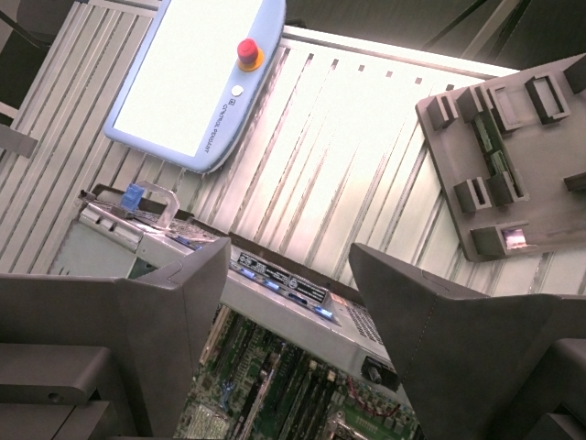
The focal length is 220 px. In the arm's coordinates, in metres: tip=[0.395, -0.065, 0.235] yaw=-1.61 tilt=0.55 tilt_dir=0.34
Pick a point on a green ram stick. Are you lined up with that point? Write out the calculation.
Green ram stick: pixel (496, 148)
Spot straight below the gripper: (305, 250)
Error right in the picture: about 0.213 m
Error up in the picture: about 0.125 m
Picture right, in the arm's axes = (cos(yaw), sin(yaw)) = (cos(-1.61), sin(-1.61)) = (-0.039, -0.999)
Picture up, in the arm's axes = (-sin(yaw), cos(yaw)) = (0.999, -0.039)
Move = error right * picture right + error up * picture up = 0.213 * (-0.039, -0.999) + 0.125 * (0.999, -0.039) = (0.117, -0.218) m
Goal = tip + move = (0.395, -0.065) + (0.117, -0.218) = (0.512, -0.283) m
Distance to move = sqrt(0.117^2 + (-0.218)^2) = 0.247 m
Lined up (within 0.02 m)? 0.247 >= 0.02, so no
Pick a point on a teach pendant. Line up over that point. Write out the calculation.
Teach pendant: pixel (175, 74)
Spot straight below the gripper: (305, 250)
Error right in the picture: about -0.202 m
Error up in the picture: about 0.260 m
Picture right, in the arm's axes = (cos(yaw), sin(yaw)) = (cos(-1.61), sin(-1.61)) = (-0.039, -0.999)
Picture up, in the arm's axes = (-sin(yaw), cos(yaw)) = (0.999, -0.039)
Move = error right * picture right + error up * picture up = -0.202 * (-0.039, -0.999) + 0.260 * (0.999, -0.039) = (0.268, 0.192) m
Goal = tip + move = (0.395, -0.065) + (0.268, 0.192) = (0.663, 0.127) m
Distance to move = sqrt(0.268^2 + 0.192^2) = 0.330 m
Lined up to begin with (within 0.02 m)? 0.330 >= 0.02, so no
